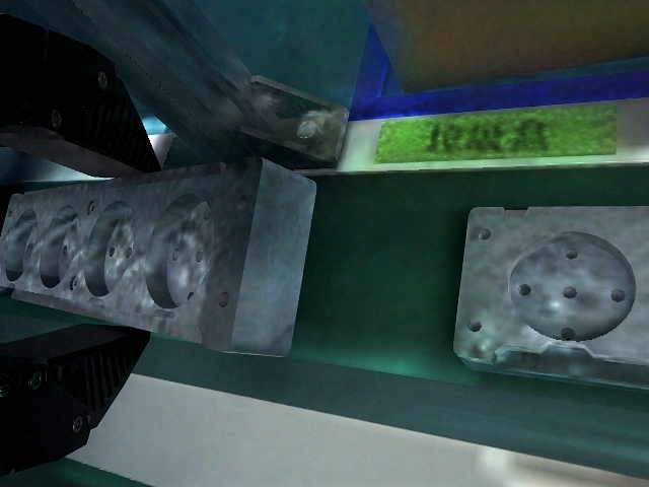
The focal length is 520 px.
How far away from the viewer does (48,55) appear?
12.8cm

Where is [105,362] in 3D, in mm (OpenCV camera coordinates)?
(-69, 38, 166)

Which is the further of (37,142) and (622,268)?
(622,268)

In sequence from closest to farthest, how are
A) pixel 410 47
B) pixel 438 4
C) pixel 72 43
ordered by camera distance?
pixel 72 43, pixel 438 4, pixel 410 47

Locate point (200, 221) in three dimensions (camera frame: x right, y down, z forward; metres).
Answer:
(-0.041, -0.007, 0.172)

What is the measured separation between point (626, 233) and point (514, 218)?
1.33 inches

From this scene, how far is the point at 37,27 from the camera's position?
12.3cm

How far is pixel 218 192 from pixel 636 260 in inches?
5.01

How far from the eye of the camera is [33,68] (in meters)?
0.123

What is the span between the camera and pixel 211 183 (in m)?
0.157

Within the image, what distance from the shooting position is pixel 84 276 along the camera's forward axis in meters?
0.201

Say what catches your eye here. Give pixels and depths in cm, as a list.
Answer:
- grey metal block (151, 251): 17.5 cm

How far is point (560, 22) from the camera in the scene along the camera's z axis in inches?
7.89

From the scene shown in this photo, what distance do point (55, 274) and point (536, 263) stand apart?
0.662 ft

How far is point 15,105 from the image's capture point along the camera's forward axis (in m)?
0.116

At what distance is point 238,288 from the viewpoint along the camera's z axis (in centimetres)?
13.8

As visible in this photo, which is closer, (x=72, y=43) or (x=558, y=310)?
(x=72, y=43)

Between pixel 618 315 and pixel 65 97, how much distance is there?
17.1cm
